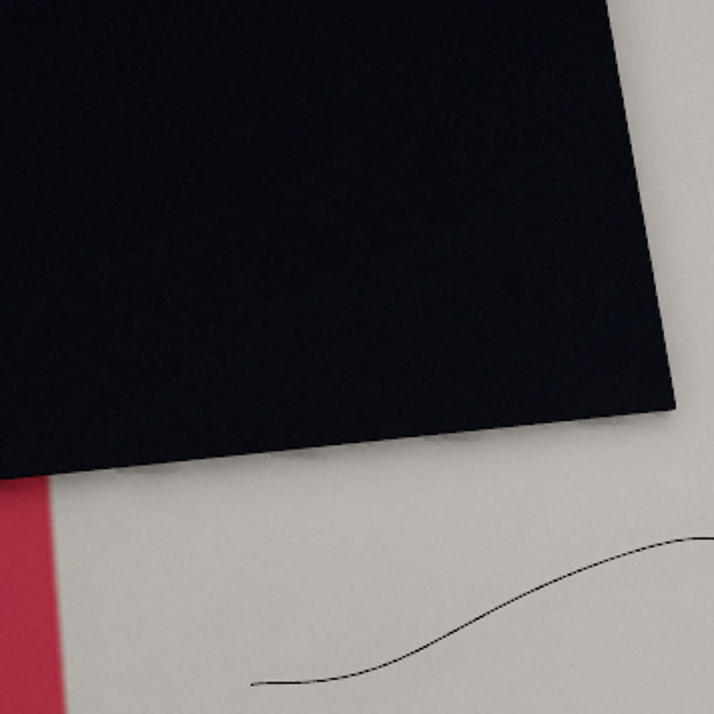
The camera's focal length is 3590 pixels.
### Camera-to-long dark fabric strip at pixel 263,281 range? In cm, please. Round it.
57

### Guess how far point 614,187 is from the lens. In cm, please. Round it.
58

### what is distance between the long dark fabric strip at pixel 263,281 and point 263,378
In cm, please. Round it.
2

### what is distance between point 137,337 and point 614,187
In cm, please. Round it.
8

### distance camera point 281,205
In cm, please. Round it.
58

### In the actual world, point 438,123 is how far from point 618,231? In cm, please. Round it.
4

### What's the distance from my viewpoint to point 137,337? In cm, please. Round it.
57

